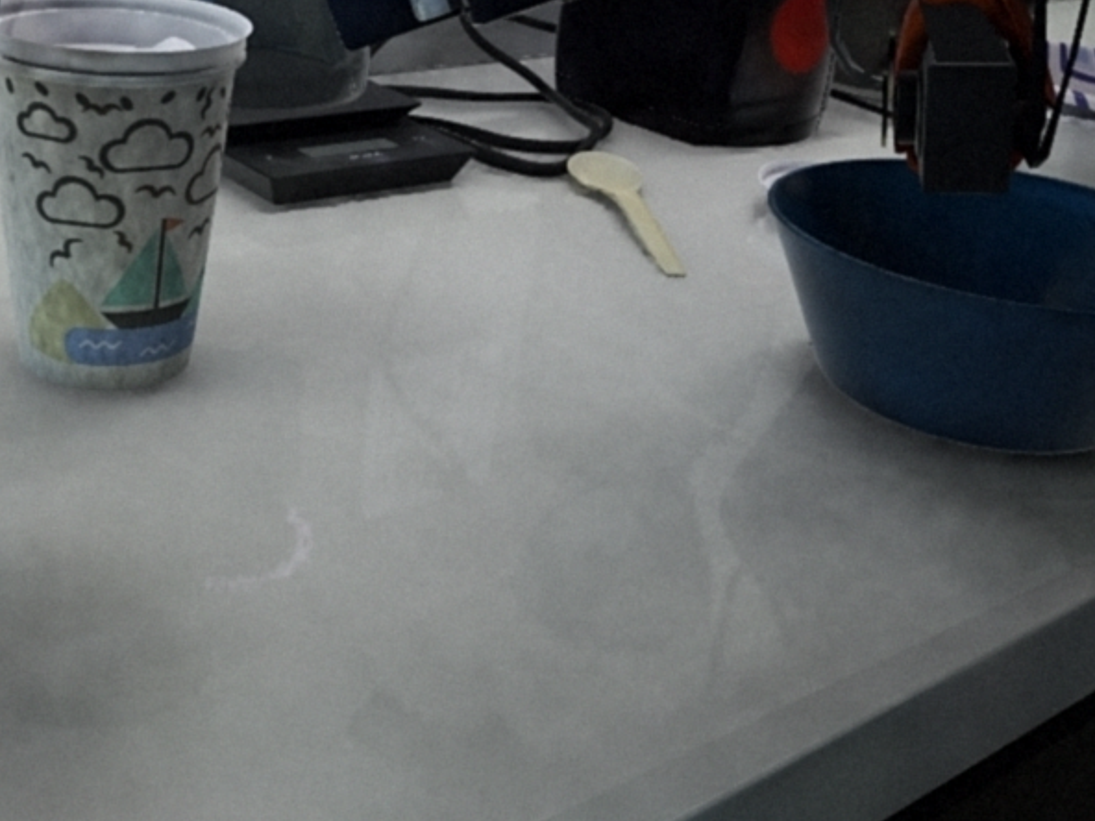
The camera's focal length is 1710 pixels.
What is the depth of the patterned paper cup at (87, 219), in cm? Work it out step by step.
Physical size ≈ 6.9 cm
Opposite edges: (2, 219), (212, 221)
Apparent size = √((212 - 2)² + (221 - 219)²) = 210 px
Distance = focal length × physical size / apparent size = 1710 × 6.9 / 210 = 56.2 cm
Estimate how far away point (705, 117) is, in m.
0.949
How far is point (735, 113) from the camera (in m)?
0.953
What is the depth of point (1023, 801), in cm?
52.8
